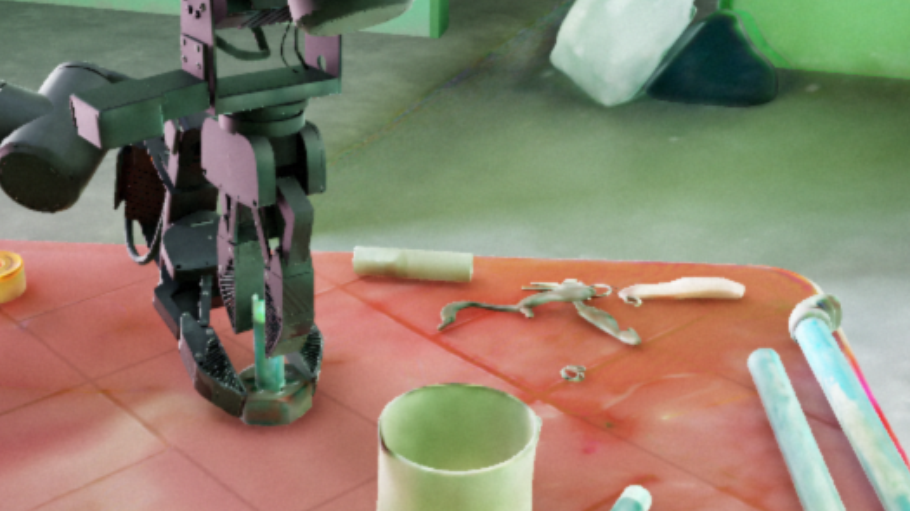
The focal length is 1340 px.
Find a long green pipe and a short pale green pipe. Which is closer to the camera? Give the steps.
Long green pipe: at (822, 496), depth ≈ 87.2 cm
Short pale green pipe: at (442, 271), depth ≈ 118.1 cm
Depths: 87.2 < 118.1
Closer: long green pipe
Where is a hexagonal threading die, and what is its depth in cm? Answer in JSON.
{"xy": [273, 406], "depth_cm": 96.7}
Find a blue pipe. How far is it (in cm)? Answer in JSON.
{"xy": [862, 432], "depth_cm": 93.9}
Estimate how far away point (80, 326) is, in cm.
110.1
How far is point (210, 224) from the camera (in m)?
1.053
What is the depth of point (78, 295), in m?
1.151
